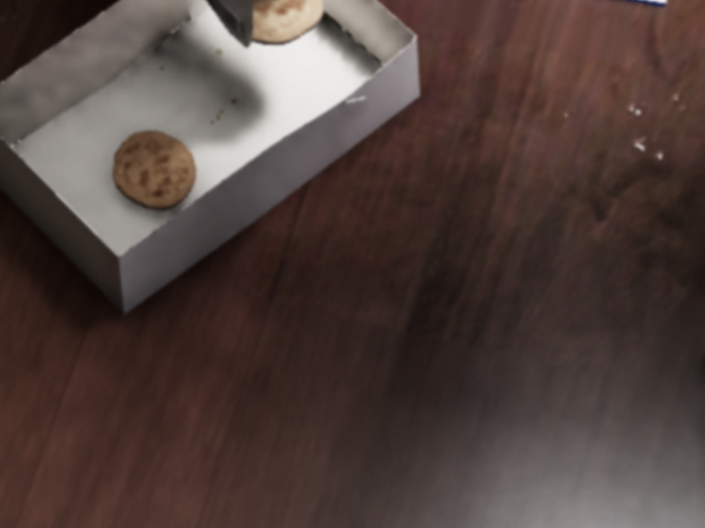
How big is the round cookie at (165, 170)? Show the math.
Physical size ~ 3.6 cm
Endpoints: (112, 170), (195, 170)
Apparent size = 195 - 112 = 83 px
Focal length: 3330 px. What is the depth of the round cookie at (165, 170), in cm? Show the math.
Depth = focal length * physical size / apparent size = 3330 * 3.6 / 83 = 144.4 cm
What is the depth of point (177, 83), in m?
1.482
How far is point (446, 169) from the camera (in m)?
1.451
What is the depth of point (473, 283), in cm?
142.0
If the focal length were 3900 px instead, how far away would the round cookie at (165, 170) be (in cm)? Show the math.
Depth = focal length * physical size / apparent size = 3900 * 3.6 / 83 = 169.2 cm
